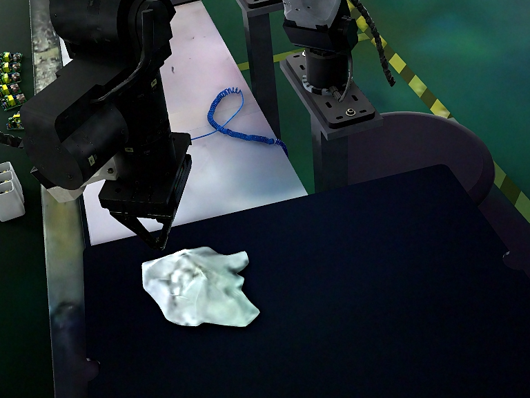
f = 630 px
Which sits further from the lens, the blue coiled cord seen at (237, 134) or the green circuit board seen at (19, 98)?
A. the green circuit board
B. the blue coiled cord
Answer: A
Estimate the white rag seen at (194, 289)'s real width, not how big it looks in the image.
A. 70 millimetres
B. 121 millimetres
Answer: B
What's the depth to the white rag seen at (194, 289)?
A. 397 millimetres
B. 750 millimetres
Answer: B
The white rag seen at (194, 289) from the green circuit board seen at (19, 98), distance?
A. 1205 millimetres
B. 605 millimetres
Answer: B
